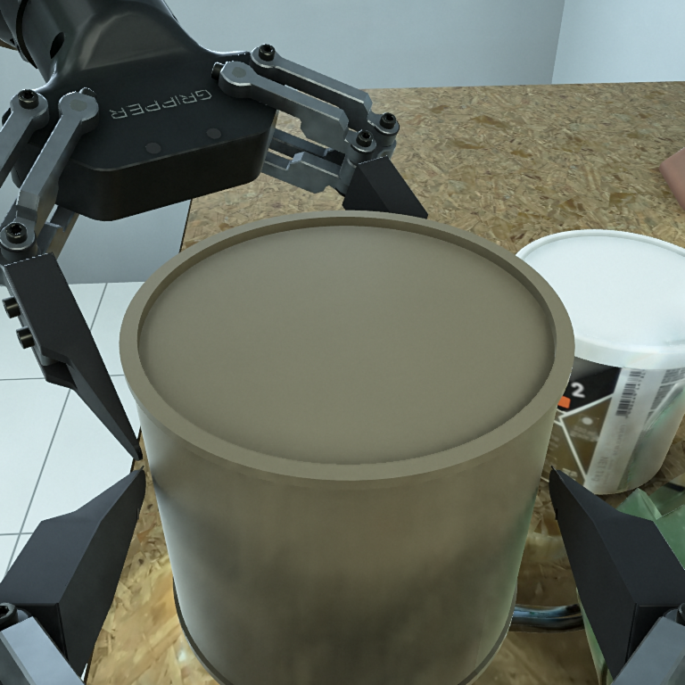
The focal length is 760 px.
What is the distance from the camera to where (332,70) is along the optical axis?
1761mm

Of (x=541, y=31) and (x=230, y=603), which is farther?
(x=541, y=31)

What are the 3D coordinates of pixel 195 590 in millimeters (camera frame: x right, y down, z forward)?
(-36, 61, 188)

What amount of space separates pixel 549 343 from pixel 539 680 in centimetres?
26.1

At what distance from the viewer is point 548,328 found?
0.597 feet

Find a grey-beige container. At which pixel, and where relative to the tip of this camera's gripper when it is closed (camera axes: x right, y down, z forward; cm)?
(431, 355), offset (1.9, -2.6, -2.5)

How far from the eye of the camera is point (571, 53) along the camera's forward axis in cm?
166.8

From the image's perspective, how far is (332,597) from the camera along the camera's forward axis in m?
0.163

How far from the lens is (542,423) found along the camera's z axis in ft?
0.526

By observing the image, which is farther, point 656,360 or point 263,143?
point 656,360

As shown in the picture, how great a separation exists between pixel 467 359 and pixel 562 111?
88.6 cm

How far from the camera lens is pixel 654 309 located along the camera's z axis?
416mm

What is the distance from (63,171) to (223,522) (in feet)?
0.400

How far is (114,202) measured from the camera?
0.760 ft

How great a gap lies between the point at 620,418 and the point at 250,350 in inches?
12.02

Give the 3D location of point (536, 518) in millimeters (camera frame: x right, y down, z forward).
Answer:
(116, 105, 452)

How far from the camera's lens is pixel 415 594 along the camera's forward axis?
166 millimetres

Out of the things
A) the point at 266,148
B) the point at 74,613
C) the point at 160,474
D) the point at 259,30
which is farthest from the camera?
the point at 259,30
